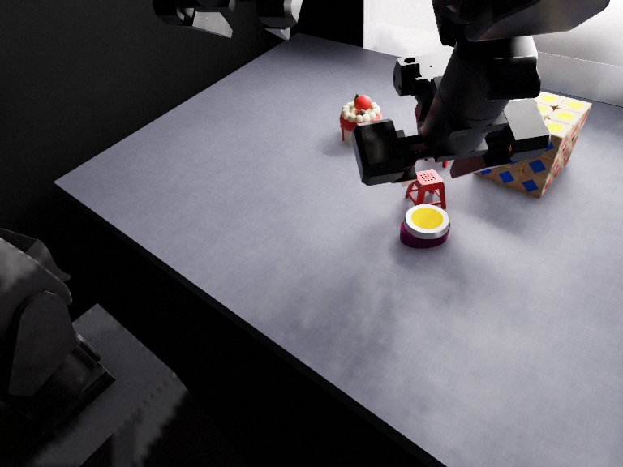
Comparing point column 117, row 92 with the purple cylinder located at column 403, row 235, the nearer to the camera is the purple cylinder located at column 403, row 235.
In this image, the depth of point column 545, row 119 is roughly 45.8 centimeters.
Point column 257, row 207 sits 52.7 centimeters from the camera.
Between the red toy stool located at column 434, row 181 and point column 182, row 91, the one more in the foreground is the red toy stool located at column 434, row 181.
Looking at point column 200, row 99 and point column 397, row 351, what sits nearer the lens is point column 397, row 351.
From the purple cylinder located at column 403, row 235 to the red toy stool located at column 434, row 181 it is 7.8 centimeters.
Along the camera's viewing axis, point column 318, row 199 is 52.5 centimeters out.
